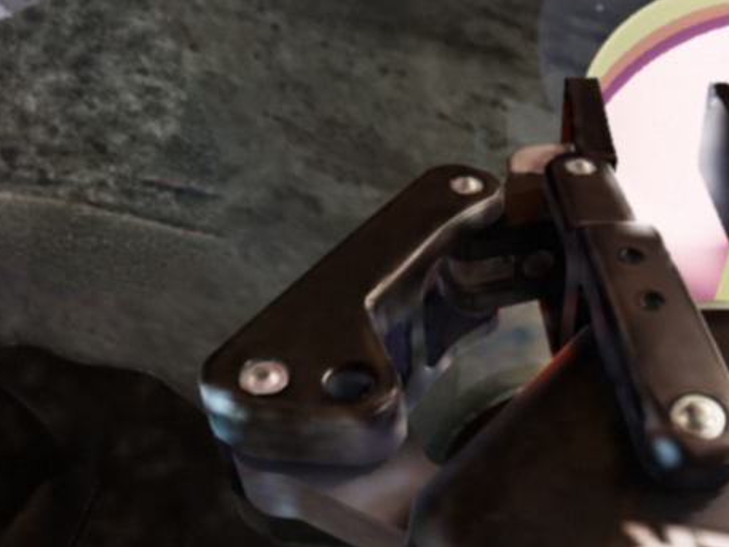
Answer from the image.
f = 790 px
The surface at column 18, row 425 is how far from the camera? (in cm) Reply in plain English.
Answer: The depth is 40.5 centimetres.
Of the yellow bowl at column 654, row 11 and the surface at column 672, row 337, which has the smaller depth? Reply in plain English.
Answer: It's the surface at column 672, row 337.
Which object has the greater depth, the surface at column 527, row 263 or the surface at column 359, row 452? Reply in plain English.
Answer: Looks like the surface at column 527, row 263.
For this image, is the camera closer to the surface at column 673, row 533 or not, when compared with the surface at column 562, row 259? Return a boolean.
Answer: true
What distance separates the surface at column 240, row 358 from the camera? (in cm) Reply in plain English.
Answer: Roughly 9.1 centimetres from the viewpoint.
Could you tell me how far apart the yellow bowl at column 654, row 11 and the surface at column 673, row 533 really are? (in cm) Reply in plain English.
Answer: 19.5 centimetres or so.
